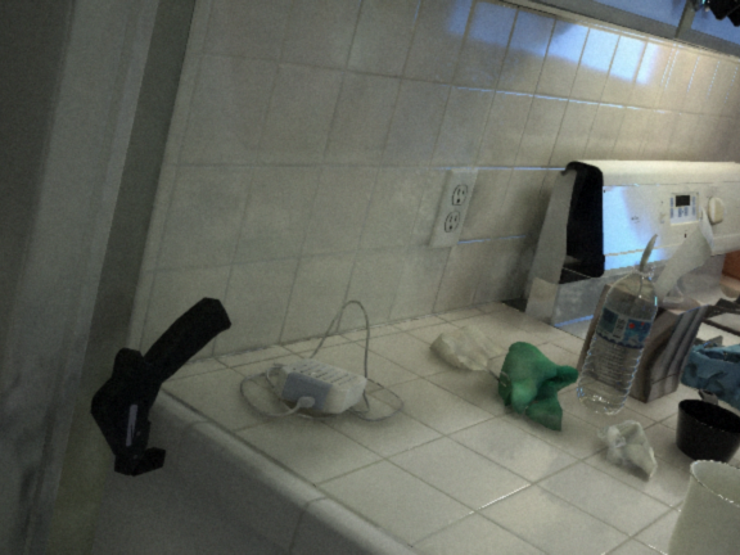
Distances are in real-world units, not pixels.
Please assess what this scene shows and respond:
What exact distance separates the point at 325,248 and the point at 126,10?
0.440m

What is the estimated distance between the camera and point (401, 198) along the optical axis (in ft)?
4.451

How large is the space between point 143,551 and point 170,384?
0.573 ft

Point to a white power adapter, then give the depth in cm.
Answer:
(338, 386), 109.0 cm

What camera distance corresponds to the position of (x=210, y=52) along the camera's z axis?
1.008m

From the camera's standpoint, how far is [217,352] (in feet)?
3.881

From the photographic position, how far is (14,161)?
91.7 cm

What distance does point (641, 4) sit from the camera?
3.257 ft

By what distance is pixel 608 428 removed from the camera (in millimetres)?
1209

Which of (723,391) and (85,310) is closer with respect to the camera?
(85,310)

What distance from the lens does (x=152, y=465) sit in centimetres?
100.8

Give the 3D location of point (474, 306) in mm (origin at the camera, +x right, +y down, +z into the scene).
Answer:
(160, 44, 1617)

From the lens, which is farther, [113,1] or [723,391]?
[723,391]

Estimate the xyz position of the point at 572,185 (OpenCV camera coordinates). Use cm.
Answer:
(30.6, -13.9, 159.6)

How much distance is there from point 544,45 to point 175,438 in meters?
0.811

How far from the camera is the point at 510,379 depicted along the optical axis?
4.109 ft

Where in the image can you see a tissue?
[699, 247]

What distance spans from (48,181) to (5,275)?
0.096 metres

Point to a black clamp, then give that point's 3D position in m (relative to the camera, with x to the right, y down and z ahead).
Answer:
(120, 428), at (-0.224, 0.135, 0.952)

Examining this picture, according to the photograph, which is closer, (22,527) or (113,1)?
(113,1)
